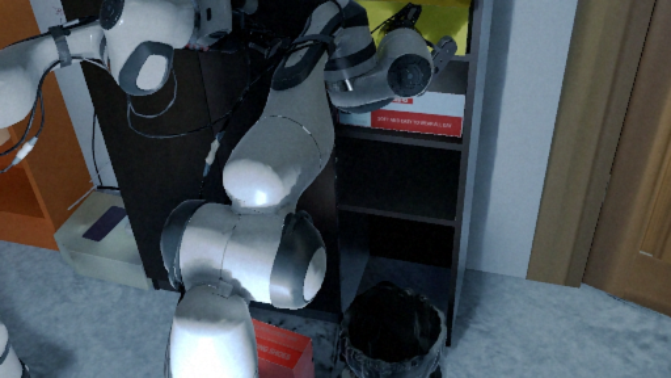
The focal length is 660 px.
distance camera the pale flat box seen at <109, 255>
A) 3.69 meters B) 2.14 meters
B
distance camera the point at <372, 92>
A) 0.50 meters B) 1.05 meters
B
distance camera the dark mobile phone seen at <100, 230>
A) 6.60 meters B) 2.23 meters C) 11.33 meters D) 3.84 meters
B
